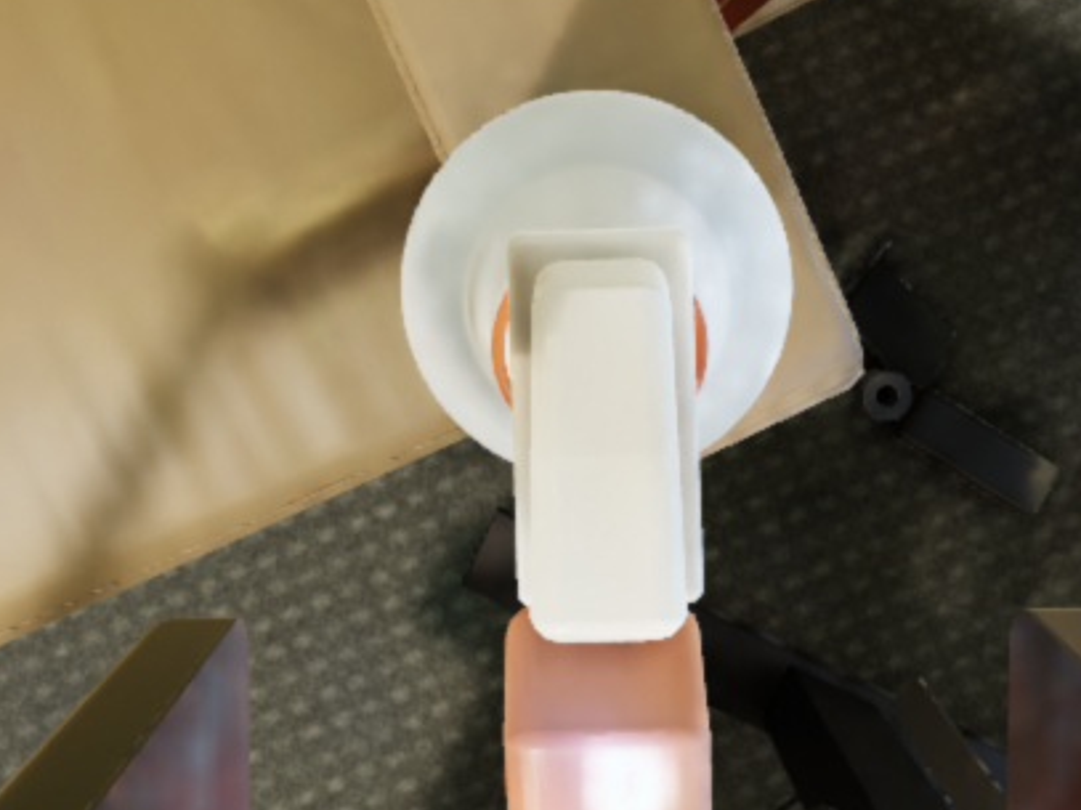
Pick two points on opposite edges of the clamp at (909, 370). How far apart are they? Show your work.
Physical size ≈ 24.1 cm
Edge pixels: (845, 281), (1011, 509)
Size in pixels = √((1011 - 845)² + (509 - 281)²) = 282 px
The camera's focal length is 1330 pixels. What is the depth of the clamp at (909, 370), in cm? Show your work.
Depth = focal length × physical size / size in pixels = 1330 × 24.1 / 282 = 113.7 cm
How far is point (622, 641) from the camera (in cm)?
12.7
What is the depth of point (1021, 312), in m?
1.152
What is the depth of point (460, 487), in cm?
113.9
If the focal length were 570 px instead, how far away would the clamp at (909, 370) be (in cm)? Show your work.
Depth = focal length × physical size / size in pixels = 570 × 24.1 / 282 = 48.7 cm
